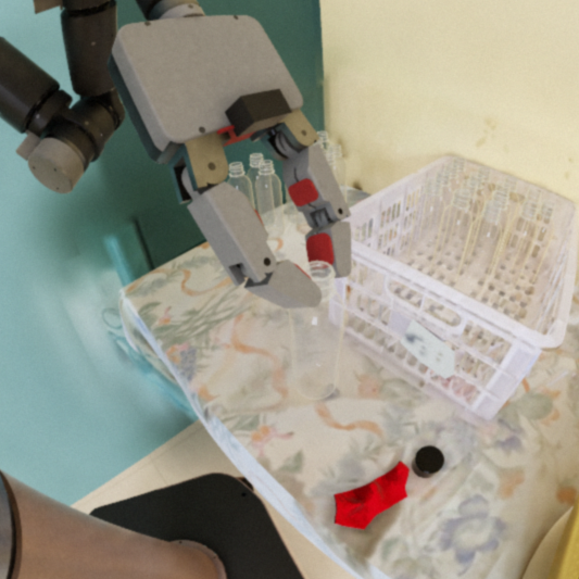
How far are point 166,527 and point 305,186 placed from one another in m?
0.81

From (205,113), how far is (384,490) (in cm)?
39.8

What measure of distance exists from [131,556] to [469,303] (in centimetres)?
49.3

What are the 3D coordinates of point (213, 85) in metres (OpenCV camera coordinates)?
(-0.058, -0.152, 0.205)

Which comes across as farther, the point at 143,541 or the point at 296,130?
the point at 143,541

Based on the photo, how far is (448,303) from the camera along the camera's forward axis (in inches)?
12.50

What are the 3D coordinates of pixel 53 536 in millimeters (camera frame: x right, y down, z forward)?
(-210, 220, 176)

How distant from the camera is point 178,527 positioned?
61.2 centimetres

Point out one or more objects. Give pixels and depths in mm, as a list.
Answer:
- white plastic crate (488, 392): 326 mm
- red cloth (374, 498): 282 mm
- clear bottle (307, 344): 296 mm
- black cap (430, 454): 316 mm

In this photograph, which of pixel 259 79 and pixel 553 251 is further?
pixel 553 251

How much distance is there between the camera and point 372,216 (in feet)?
1.56

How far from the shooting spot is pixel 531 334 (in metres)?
0.25

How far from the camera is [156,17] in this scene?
19.0 cm

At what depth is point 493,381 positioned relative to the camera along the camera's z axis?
31.8cm

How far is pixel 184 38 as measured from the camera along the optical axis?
189mm

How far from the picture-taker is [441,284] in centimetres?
31.3

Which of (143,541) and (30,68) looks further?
(143,541)

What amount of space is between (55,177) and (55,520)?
37.1 centimetres
